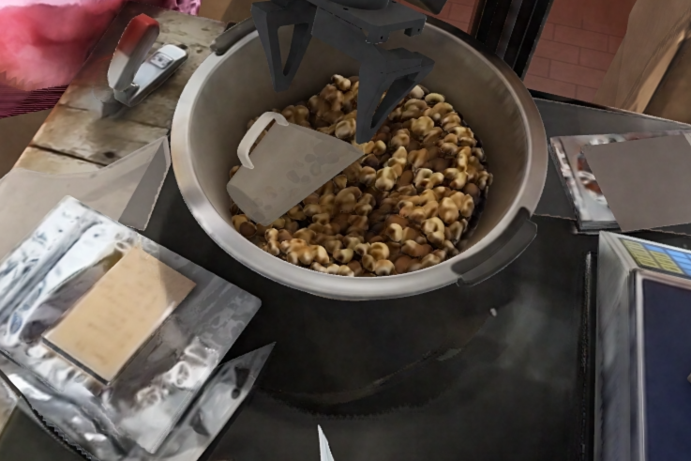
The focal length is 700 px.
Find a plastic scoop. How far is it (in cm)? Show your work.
Position in the image: (297, 150)
Edge pixels: (230, 196), (317, 131)
Apparent span = sqrt((317 - 230)^2 + (196 - 131)^2) = 109 px
Physical span: about 9.2 cm
Distance from the camera = focal length * physical span / apparent span = 700 * 9.2 / 109 = 59.1 cm
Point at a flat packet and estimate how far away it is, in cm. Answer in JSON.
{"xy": [658, 196], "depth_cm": 67.5}
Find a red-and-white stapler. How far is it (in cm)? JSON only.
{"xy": [139, 82], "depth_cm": 78.4}
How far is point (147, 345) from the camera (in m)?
0.587
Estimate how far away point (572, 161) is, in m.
0.703
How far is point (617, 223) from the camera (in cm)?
66.6
